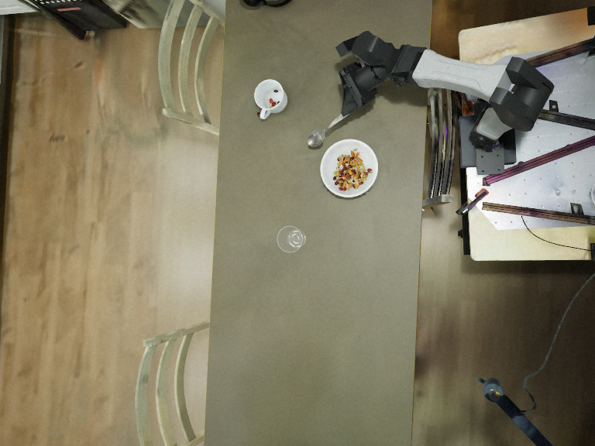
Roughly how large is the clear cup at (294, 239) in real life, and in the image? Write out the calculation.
Physical span ≈ 8.4 cm
Edges: (277, 239), (306, 239)
Span in pixels = 306 − 277 = 29 px
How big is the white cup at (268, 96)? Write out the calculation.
Physical span ≈ 10.1 cm
Edges: (261, 82), (276, 112)
Span in pixels = √((276 − 261)² + (112 − 82)²) = 34 px
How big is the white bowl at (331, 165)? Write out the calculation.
Physical span ≈ 16.4 cm
Edges: (349, 139), (349, 197)
Span in pixels = 197 − 139 = 58 px
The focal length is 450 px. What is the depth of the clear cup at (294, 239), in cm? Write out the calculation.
Distance from the camera = focal length × physical span ÷ span in pixels = 450 × 8.4 ÷ 29 = 130.3 cm
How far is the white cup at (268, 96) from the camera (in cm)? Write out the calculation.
Distance from the camera = focal length × physical span ÷ span in pixels = 450 × 10.1 ÷ 34 = 133.7 cm
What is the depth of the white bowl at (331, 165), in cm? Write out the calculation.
Distance from the camera = focal length × physical span ÷ span in pixels = 450 × 16.4 ÷ 58 = 127.2 cm
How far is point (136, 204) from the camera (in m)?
2.565
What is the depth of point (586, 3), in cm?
200.1
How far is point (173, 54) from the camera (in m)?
2.526
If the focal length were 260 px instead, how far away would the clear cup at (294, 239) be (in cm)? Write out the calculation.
Distance from the camera = focal length × physical span ÷ span in pixels = 260 × 8.4 ÷ 29 = 75.3 cm
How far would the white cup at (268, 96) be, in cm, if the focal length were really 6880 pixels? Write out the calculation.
Distance from the camera = focal length × physical span ÷ span in pixels = 6880 × 10.1 ÷ 34 = 2043.8 cm
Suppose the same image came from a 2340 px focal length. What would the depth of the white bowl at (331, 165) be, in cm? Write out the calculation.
Distance from the camera = focal length × physical span ÷ span in pixels = 2340 × 16.4 ÷ 58 = 661.7 cm
